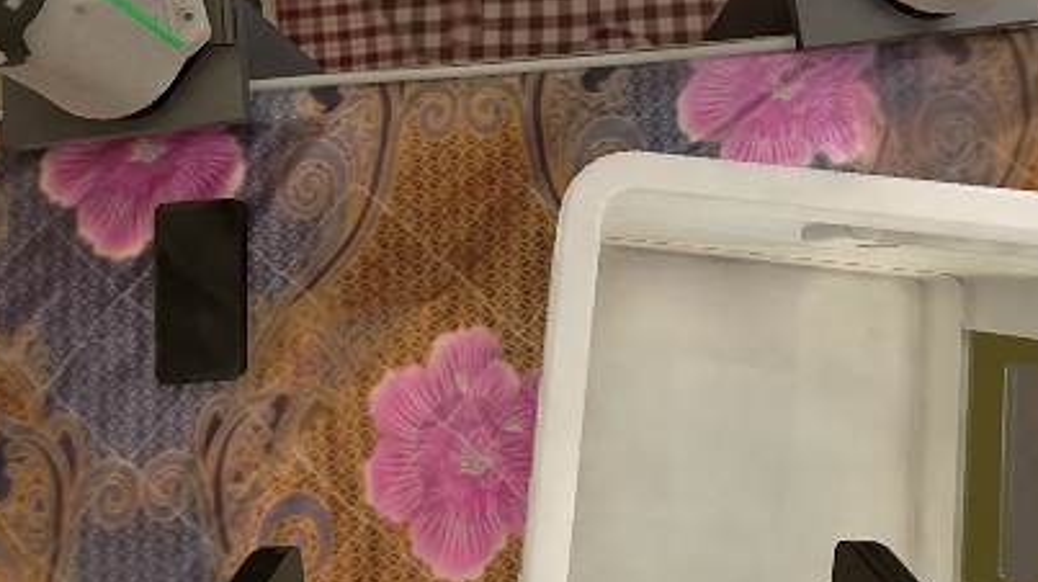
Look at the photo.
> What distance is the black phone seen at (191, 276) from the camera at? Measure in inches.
18
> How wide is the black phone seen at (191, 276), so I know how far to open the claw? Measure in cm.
9
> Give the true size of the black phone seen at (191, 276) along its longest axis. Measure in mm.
170
